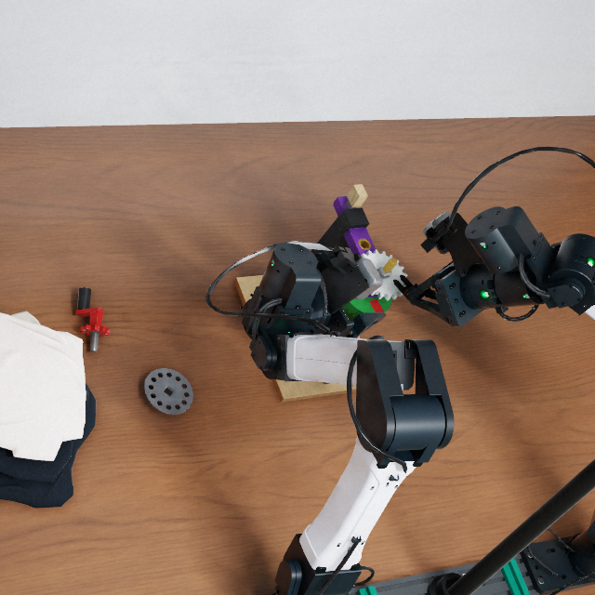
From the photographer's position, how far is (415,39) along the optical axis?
8.618ft

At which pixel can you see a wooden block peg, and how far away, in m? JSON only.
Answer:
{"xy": [354, 195], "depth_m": 2.324}

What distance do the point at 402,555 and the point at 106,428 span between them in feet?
1.427

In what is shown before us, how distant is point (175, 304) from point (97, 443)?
0.263 metres

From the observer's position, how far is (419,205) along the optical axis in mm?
2730

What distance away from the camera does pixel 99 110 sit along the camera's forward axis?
2.501 metres

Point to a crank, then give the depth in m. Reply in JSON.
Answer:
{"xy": [93, 331], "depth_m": 2.306}

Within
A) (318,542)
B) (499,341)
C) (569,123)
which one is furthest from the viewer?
(569,123)

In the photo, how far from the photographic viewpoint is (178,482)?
2.269 meters

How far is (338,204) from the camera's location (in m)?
2.351

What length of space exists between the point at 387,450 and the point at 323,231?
28.85 inches

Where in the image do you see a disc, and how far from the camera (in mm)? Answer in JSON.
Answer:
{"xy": [173, 390], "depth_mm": 2320}

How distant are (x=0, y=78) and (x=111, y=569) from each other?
0.678m

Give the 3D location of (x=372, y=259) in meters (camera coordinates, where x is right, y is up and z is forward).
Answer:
(0.098, 0.049, 2.303)

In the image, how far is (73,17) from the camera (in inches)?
90.43

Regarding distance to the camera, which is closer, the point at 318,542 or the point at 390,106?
the point at 318,542

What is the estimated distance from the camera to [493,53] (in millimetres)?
2739

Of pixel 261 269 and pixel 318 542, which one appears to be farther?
pixel 261 269

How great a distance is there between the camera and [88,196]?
8.060ft

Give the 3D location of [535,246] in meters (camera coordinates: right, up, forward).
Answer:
(0.282, 0.060, 2.093)
